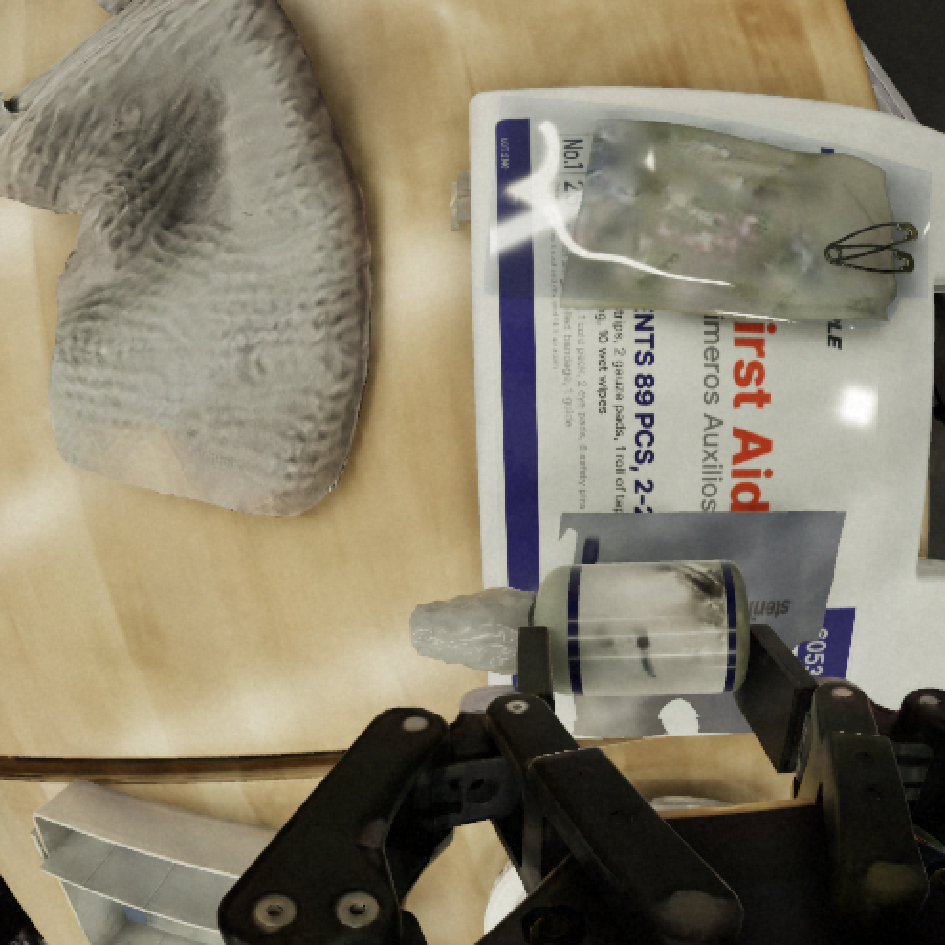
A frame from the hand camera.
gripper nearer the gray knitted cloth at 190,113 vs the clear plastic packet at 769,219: The clear plastic packet
